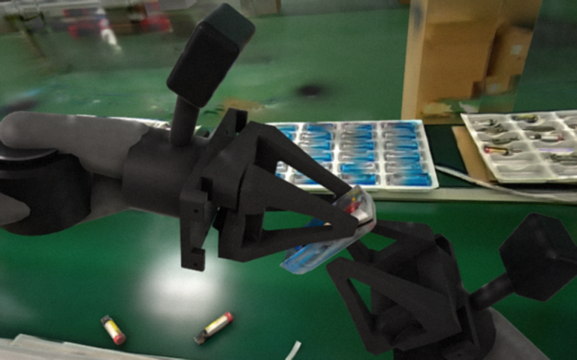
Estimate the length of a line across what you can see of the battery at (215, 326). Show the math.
True span ≈ 6.8 cm
Endpoints: (196, 341), (231, 315)
Apparent span = √((231 − 196)² + (341 − 315)²) = 44 px
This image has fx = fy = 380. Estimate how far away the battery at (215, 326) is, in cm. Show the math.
Distance = focal length × true span ÷ apparent span = 380 × 6.8 ÷ 44 = 58.7 cm
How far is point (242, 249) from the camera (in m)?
0.236
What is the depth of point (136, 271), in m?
0.758
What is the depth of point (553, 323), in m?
0.581
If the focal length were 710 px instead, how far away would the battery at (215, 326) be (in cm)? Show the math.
Distance = focal length × true span ÷ apparent span = 710 × 6.8 ÷ 44 = 109.7 cm
